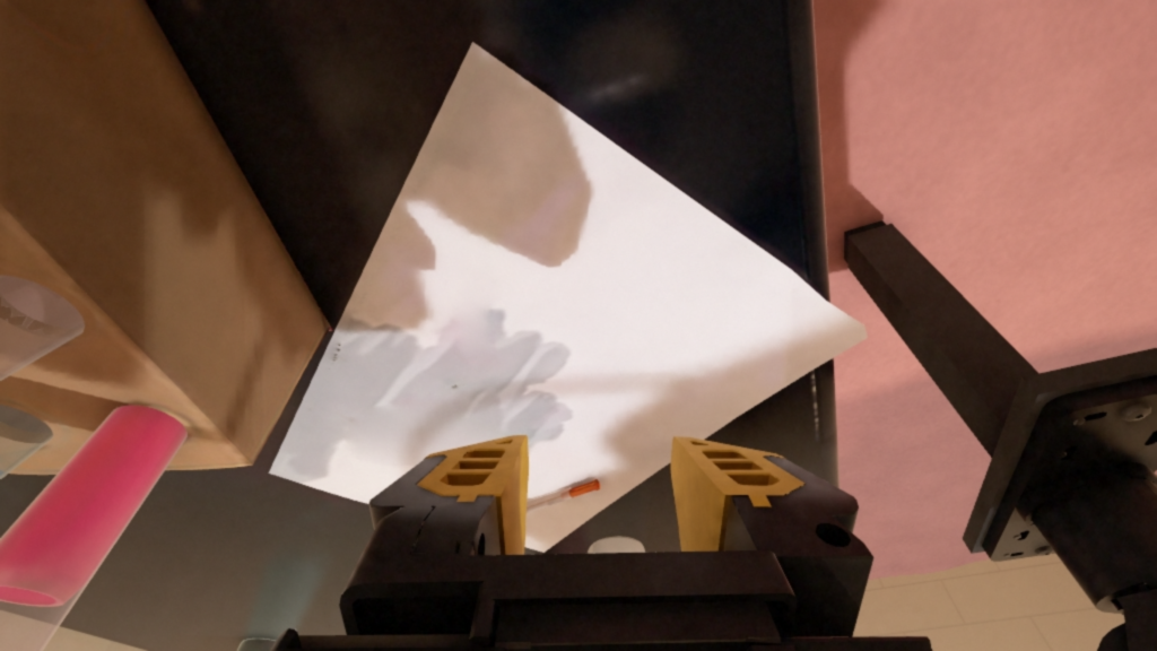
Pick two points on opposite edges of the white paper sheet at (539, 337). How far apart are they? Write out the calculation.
Actual span ≈ 21.2 cm
Endpoints: (369, 256), (723, 426)
Apparent span = √((723 − 369)² + (426 − 256)²) = 393 px
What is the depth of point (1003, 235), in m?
0.526
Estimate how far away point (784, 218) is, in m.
0.198
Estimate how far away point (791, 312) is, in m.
0.229
